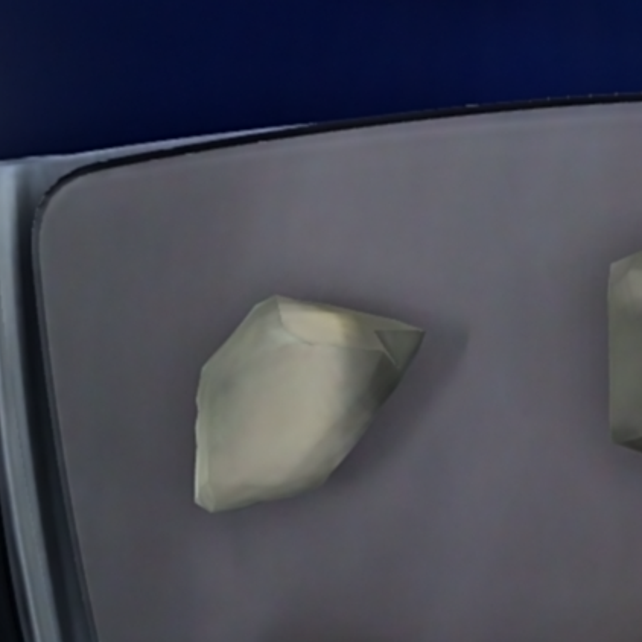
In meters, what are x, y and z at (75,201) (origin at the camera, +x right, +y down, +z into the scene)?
(-0.035, -0.017, 0.110)

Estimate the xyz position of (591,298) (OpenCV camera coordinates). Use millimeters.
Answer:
(37, -3, 106)

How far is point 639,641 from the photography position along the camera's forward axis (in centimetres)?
10.7

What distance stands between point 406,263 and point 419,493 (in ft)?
0.10

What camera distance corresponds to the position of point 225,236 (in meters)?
0.11

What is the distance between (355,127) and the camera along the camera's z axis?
0.11 metres

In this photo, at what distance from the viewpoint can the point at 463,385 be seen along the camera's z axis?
0.352 ft

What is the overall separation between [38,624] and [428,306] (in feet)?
0.27

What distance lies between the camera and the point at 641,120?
0.10 meters

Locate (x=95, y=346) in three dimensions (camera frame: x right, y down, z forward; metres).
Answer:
(-0.032, 0.003, 0.110)

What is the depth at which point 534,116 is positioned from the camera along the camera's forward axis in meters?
0.10

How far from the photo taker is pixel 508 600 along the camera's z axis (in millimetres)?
108

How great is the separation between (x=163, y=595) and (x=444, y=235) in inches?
2.55

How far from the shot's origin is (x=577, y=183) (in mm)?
105

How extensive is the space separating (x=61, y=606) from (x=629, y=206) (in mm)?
107

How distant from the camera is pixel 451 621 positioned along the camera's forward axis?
0.11 meters
